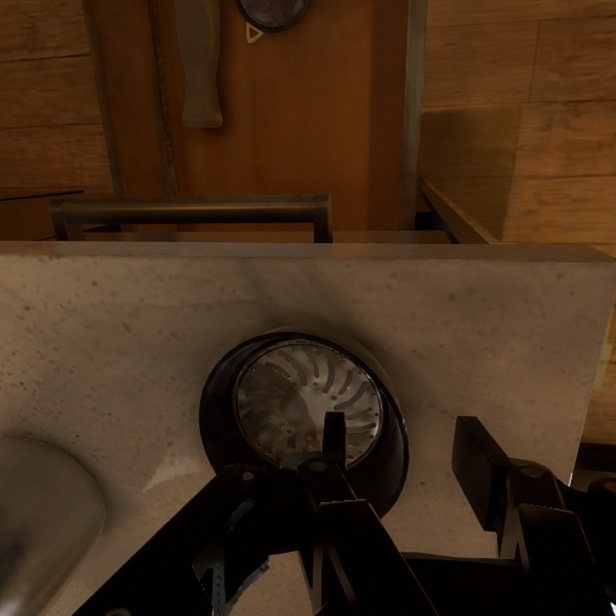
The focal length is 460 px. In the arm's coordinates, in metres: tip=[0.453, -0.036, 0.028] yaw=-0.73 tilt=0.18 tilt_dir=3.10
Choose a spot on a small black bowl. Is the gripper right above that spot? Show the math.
Small black bowl: at (226, 432)
Going straight down, the gripper lands at: (398, 420)
Gap right in the image ≈ -0.076 m
Gap up in the image ≈ -0.022 m
Image right, in the arm's axes = (cos(yaw), sin(yaw)) = (cos(-0.73), sin(-0.73)) = (0.745, -0.667)
Image up, in the arm's axes = (-sin(yaw), cos(yaw)) = (0.667, 0.745)
Move = gap right × image right + gap up × image up = -0.076 × (0.745, -0.667) + (-0.022) × (0.667, 0.745) = (-0.071, 0.034) m
Goal = tip + move = (0.453, -0.036) + (-0.071, 0.034) = (0.382, -0.002) m
Distance to move = √((-0.071)² + 0.034²) = 0.079 m
Lined up (within 0.02 m)? 0.079 ≥ 0.02, so no
